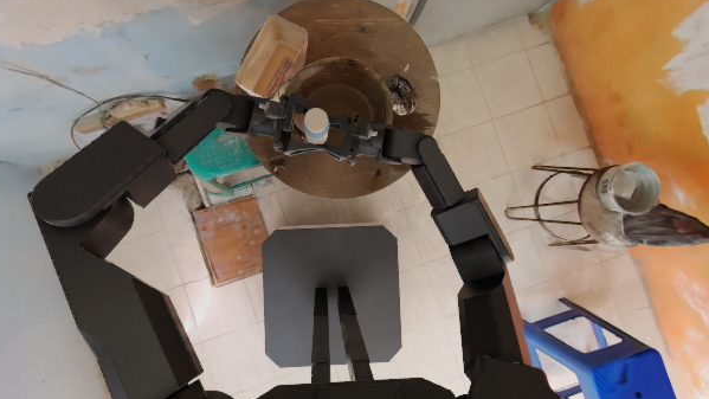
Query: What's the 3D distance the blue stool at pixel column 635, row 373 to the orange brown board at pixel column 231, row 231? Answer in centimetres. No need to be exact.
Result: The distance of the blue stool at pixel column 635, row 373 from the orange brown board at pixel column 231, row 231 is about 179 centimetres.
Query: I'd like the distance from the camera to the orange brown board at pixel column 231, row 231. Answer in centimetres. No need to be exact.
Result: The distance from the camera to the orange brown board at pixel column 231, row 231 is 160 centimetres.
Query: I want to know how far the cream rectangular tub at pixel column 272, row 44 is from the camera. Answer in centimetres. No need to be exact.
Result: In camera coordinates, the cream rectangular tub at pixel column 272, row 44 has a depth of 85 centimetres.
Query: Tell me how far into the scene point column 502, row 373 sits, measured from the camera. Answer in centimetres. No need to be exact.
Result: Looking through the camera, point column 502, row 373 is about 43 centimetres away.
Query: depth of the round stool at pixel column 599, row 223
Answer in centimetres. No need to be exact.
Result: The range from the camera to the round stool at pixel column 599, row 223 is 133 centimetres.
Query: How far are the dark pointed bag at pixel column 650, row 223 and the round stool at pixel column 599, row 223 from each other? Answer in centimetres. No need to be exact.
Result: Measured point to point, the dark pointed bag at pixel column 650, row 223 and the round stool at pixel column 599, row 223 are 15 centimetres apart.
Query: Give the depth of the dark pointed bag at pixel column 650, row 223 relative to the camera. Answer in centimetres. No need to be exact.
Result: The range from the camera to the dark pointed bag at pixel column 650, row 223 is 126 centimetres.
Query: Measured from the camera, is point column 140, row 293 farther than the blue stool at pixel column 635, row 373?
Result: no
